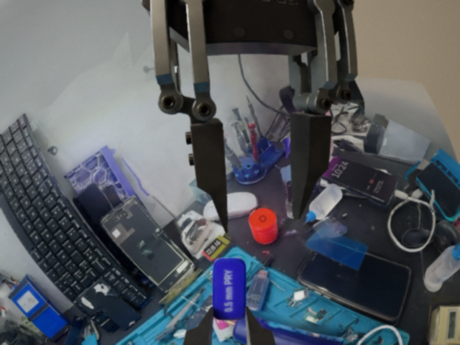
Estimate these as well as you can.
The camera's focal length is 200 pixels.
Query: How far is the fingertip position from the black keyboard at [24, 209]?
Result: around 11.9 inches
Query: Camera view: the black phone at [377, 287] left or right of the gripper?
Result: right
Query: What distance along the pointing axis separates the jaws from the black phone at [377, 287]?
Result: around 2.0 inches
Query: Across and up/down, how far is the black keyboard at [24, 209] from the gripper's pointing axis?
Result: 11.6 inches to the left, 1.6 inches up
